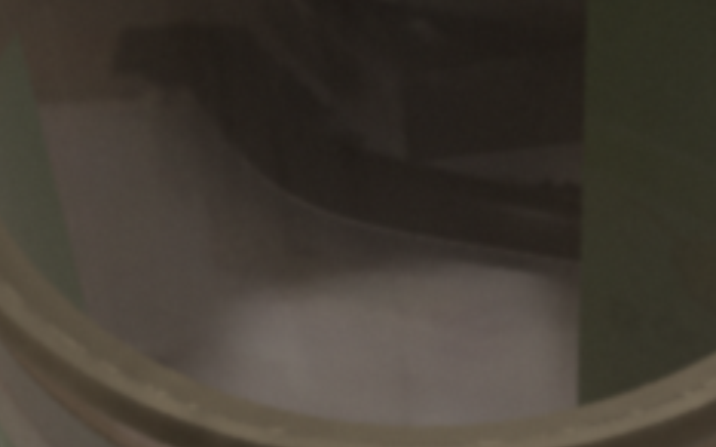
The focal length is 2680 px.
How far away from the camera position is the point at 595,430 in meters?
0.18

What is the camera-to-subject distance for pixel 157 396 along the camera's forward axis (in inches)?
7.23

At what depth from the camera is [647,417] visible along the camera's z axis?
0.592 feet

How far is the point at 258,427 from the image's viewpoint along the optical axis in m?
0.18

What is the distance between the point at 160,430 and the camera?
184 mm

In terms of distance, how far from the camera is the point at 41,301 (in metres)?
0.19

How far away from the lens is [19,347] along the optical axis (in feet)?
0.62

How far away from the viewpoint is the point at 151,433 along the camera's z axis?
18.5 cm

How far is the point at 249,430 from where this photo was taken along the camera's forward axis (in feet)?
0.60
